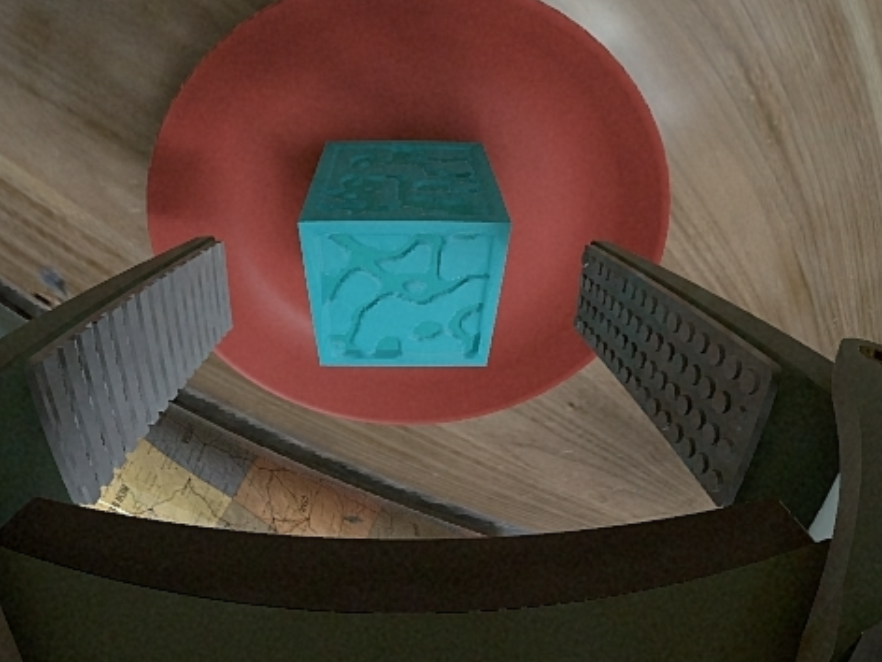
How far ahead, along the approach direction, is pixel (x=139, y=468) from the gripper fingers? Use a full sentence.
The along-axis distance from the fingertips to pixel (x=139, y=468) works out to 32 millimetres.
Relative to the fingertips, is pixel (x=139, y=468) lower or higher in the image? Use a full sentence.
Pixel (x=139, y=468) is lower in the image.
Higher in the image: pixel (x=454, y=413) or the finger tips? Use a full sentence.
The finger tips are higher in the image.
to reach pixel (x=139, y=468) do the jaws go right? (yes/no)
No
